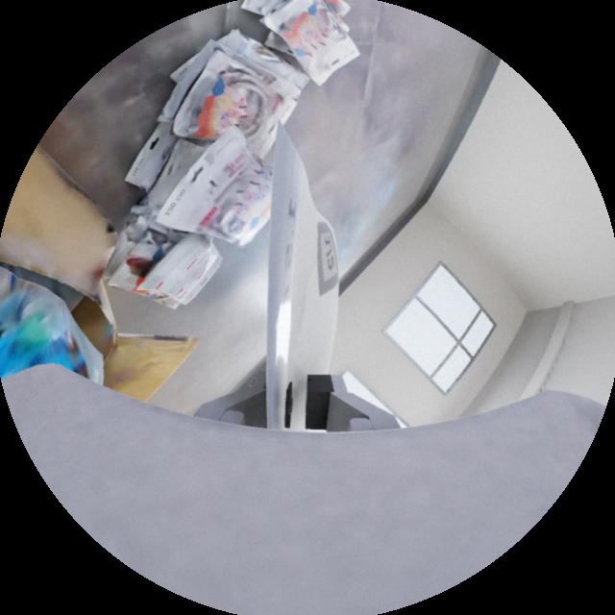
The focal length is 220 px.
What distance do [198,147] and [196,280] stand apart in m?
0.276

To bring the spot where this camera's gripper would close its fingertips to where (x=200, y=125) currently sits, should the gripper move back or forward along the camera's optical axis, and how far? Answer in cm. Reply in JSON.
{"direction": "forward", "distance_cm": 16.3}

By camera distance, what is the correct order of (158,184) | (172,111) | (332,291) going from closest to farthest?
(332,291), (172,111), (158,184)

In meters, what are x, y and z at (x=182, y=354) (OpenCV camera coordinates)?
(-0.223, 0.083, 0.336)

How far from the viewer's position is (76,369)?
11.6 cm

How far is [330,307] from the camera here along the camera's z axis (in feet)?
0.318

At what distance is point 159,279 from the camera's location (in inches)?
13.30

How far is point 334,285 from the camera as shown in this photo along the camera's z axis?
0.101 metres

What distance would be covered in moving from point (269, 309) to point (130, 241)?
43.5 cm

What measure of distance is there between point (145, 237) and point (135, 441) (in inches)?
16.27

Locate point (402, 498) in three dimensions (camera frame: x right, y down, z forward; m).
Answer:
(0.014, 0.028, 0.021)

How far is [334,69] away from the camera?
30.8 centimetres

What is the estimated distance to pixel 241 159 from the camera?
283mm

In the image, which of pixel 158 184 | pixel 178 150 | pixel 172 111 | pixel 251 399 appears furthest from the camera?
pixel 158 184

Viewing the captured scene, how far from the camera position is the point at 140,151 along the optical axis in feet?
0.850

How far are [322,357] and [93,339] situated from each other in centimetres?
34.5

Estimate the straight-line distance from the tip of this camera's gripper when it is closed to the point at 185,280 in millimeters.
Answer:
408

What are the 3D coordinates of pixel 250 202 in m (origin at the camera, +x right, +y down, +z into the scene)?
(-0.108, -0.199, 0.368)

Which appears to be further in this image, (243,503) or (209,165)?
(209,165)

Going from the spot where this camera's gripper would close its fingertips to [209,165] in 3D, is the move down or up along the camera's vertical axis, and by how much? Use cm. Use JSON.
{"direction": "up", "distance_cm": 25.2}

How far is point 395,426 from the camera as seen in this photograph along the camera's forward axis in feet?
0.162

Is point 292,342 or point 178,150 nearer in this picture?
point 292,342

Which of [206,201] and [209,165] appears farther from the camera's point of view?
[206,201]

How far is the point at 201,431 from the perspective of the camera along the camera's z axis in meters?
0.034

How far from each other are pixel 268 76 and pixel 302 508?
547 millimetres

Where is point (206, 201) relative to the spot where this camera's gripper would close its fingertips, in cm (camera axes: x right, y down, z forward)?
(-16.3, -20.9, 20.9)

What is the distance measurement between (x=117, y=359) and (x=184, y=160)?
1.186ft
